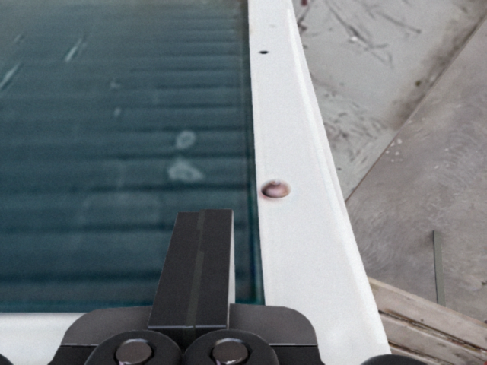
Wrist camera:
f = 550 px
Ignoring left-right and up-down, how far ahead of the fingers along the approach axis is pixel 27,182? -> 0.055 m.
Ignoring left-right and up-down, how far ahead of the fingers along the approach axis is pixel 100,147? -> 0.076 m.
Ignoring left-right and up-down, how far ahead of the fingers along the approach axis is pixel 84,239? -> 0.028 m.
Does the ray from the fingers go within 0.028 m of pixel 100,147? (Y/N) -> N.
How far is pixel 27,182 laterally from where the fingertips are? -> Left: 0.058 m.
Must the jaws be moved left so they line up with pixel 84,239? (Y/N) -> Y.
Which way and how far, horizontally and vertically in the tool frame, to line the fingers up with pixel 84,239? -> Left: 0.034 m; down: 0.011 m.
